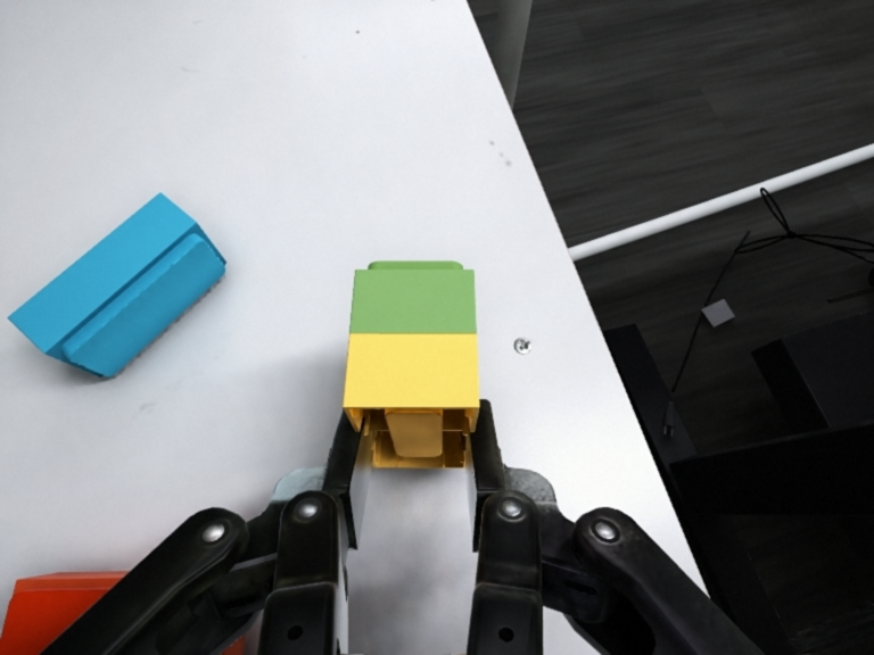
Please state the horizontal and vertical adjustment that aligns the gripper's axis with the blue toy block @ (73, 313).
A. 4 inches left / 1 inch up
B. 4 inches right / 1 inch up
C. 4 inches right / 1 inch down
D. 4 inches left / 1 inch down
A
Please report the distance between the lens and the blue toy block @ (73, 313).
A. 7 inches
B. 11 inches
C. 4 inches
A
